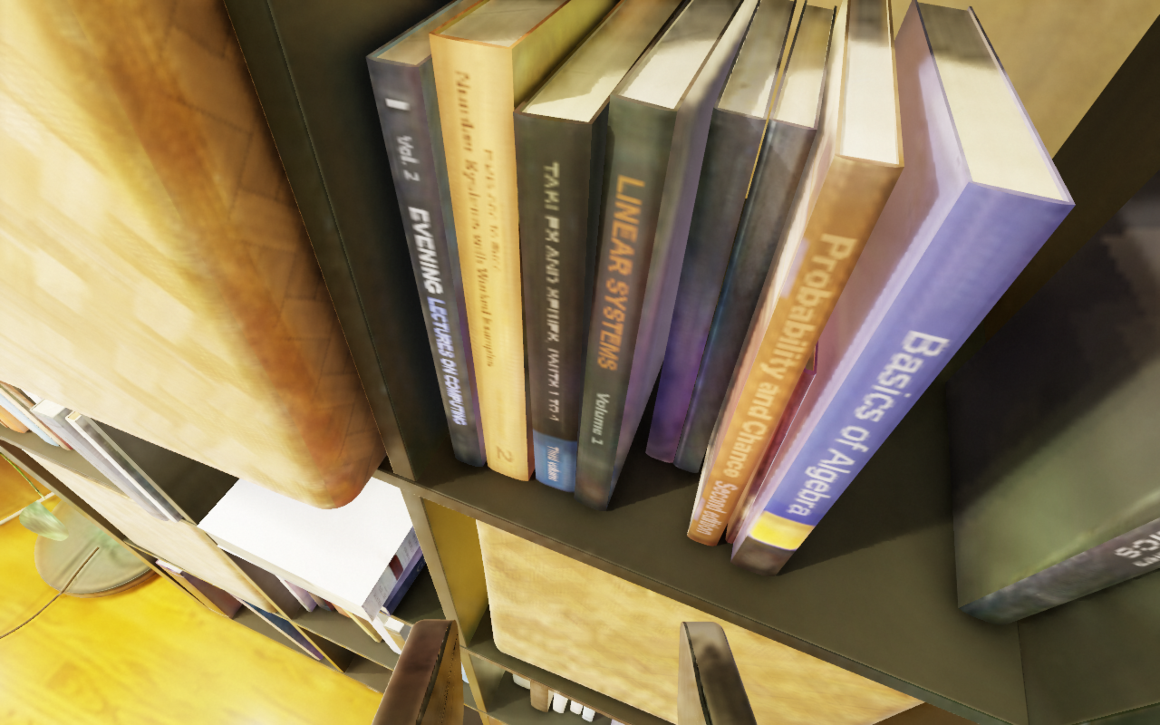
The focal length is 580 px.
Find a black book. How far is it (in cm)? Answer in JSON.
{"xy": [787, 133], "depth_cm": 19.2}
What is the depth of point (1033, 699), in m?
0.281
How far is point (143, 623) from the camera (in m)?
1.274
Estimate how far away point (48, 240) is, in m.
0.202
